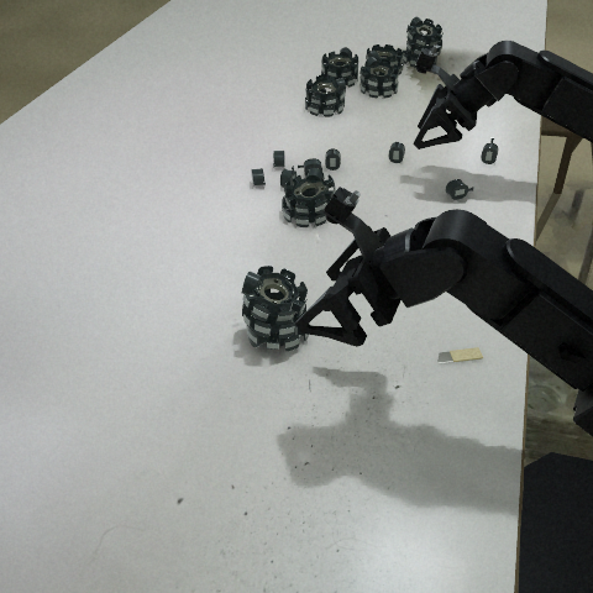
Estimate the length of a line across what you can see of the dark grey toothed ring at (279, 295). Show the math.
Actual span ~ 8.8 cm
Opposite edges: (242, 288), (306, 301)
Apparent span = sqrt((306 - 242)**2 + (301 - 288)**2) = 65 px
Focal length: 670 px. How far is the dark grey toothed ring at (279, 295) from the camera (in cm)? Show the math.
Depth = focal length * actual span / apparent span = 670 * 8.8 / 65 = 90.7 cm
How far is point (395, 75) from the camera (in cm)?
145.0
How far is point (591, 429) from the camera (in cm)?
63.7
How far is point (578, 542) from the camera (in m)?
1.29
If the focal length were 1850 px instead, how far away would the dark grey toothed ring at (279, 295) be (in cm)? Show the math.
Depth = focal length * actual span / apparent span = 1850 * 8.8 / 65 = 250.5 cm
